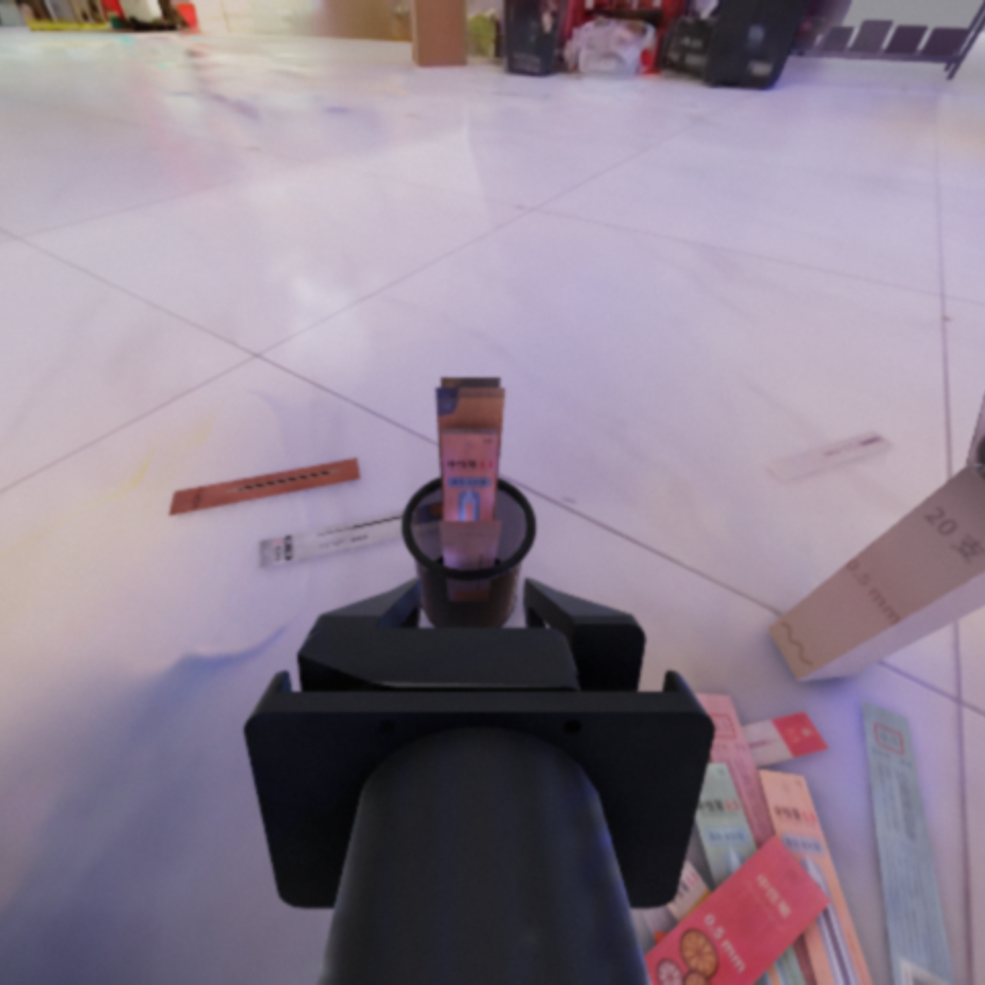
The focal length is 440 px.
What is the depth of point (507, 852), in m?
0.071
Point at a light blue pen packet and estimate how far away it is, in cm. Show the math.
Location: (897, 836)
Opposite edges: (878, 845), (929, 839)
Span in pixels = sqrt((929 - 878)^2 + (845 - 839)^2) = 51 px
True span ≈ 3.2 cm
Distance from the camera = focal length * true span / span in pixels = 440 * 3.2 / 51 = 27.6 cm
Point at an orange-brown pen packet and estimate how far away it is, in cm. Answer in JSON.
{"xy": [181, 503], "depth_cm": 43.7}
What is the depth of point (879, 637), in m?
0.268
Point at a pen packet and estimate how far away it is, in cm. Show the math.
Location: (460, 550)
Opposite edges: (441, 545), (496, 545)
Span in pixels = 496 - 441 = 55 px
True span ≈ 3.2 cm
Distance from the camera = focal length * true span / span in pixels = 440 * 3.2 / 55 = 25.6 cm
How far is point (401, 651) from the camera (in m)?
0.113
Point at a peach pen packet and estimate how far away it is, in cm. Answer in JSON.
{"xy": [789, 809], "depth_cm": 26.7}
